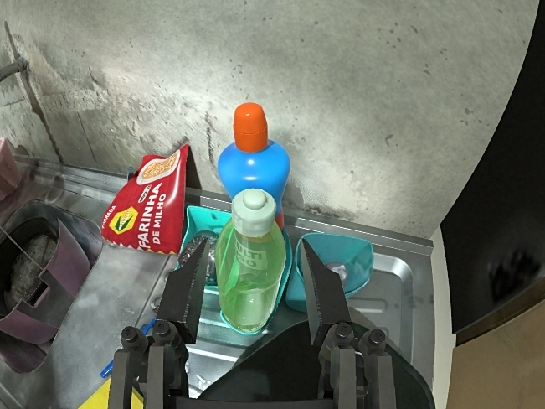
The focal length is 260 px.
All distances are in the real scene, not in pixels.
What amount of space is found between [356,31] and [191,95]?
232 millimetres

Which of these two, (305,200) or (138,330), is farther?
(305,200)

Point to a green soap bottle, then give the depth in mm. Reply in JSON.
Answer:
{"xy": [245, 266], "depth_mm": 179}

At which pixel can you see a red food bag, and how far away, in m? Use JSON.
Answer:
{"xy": [133, 219], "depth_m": 0.384}

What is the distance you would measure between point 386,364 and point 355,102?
289 mm

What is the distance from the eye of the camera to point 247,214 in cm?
15.7

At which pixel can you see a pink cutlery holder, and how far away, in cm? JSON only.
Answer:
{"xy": [2, 171], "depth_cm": 42.6}

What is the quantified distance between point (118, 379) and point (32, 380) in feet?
1.433

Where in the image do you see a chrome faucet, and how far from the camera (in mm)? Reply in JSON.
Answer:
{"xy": [2, 74], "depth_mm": 270}

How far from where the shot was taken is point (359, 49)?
0.244m

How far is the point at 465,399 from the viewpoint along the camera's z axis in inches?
27.51

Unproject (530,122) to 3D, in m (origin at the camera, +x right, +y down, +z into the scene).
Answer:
(1.131, -0.361, 0.715)

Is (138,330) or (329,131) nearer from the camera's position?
(138,330)

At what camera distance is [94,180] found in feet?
1.636

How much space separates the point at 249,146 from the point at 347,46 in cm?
16.7

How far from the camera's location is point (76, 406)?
221mm

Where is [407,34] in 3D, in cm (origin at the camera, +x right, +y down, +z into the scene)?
(14.6, -18.1, 21.6)

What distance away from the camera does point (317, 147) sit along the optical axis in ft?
1.149

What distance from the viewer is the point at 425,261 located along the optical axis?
0.396 m

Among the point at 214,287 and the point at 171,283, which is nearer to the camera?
the point at 171,283

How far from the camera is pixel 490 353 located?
70.6 cm
